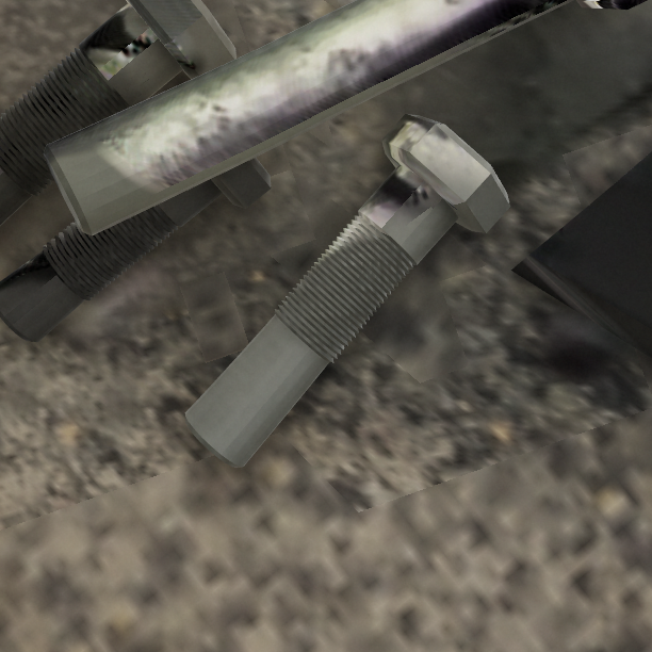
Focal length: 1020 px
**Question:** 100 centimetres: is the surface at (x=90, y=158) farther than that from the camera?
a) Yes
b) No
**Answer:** b

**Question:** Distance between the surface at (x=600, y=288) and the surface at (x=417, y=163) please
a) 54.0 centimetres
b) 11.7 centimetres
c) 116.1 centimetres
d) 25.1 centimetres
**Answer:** b

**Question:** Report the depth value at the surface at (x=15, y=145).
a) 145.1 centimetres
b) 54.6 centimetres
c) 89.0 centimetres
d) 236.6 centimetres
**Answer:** b

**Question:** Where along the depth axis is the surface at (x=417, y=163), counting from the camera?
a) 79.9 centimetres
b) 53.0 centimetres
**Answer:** b

